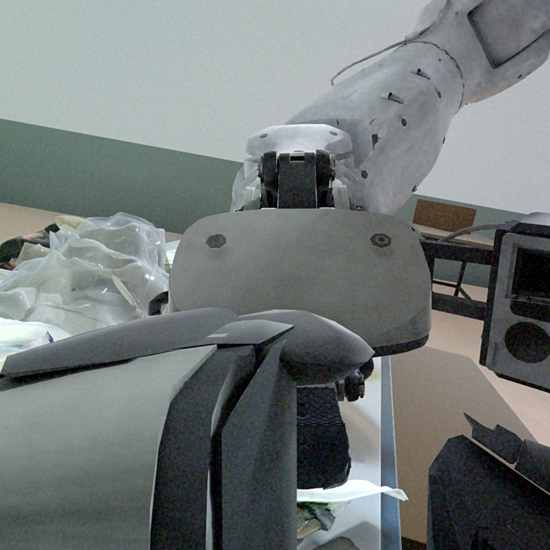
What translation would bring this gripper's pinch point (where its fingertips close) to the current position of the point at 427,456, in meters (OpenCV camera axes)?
(0.279, 0.314, 0.829)

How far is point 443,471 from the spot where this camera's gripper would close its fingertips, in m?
0.01

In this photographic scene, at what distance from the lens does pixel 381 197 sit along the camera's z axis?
307mm

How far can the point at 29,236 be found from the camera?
0.64 metres

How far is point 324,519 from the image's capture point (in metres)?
0.27

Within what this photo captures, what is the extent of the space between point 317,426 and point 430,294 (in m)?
0.04

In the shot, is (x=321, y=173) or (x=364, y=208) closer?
(x=321, y=173)

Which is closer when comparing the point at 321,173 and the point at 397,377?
the point at 321,173

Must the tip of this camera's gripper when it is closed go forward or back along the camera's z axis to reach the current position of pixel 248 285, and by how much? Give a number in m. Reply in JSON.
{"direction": "forward", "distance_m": 0.038}

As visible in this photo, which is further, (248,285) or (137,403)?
(248,285)

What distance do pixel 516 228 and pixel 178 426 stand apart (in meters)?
0.18

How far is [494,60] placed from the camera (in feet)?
1.47

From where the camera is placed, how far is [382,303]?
3.92 inches

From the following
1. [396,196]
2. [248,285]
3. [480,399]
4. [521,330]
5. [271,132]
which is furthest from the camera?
[480,399]

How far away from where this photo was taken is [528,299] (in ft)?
0.60

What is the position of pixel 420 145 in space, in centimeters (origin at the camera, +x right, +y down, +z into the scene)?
(10.6, -9.4, 34.2)

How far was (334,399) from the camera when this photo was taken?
0.13 metres

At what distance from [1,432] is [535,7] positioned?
53.6 cm

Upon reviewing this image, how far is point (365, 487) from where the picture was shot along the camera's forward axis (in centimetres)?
27.4

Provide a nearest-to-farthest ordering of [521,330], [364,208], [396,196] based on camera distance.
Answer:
[521,330] → [364,208] → [396,196]

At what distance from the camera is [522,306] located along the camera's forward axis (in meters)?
0.18

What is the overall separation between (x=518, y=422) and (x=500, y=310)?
1097 millimetres

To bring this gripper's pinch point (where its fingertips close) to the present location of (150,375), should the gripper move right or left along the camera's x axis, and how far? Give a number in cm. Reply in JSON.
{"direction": "left", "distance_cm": 1.9}

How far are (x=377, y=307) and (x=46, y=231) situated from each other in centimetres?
65.9

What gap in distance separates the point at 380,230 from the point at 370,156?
0.20m

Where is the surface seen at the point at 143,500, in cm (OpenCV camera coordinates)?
(-0.6, 1.0, 2.1)

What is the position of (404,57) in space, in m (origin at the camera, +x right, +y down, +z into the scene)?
(0.106, -0.179, 0.386)
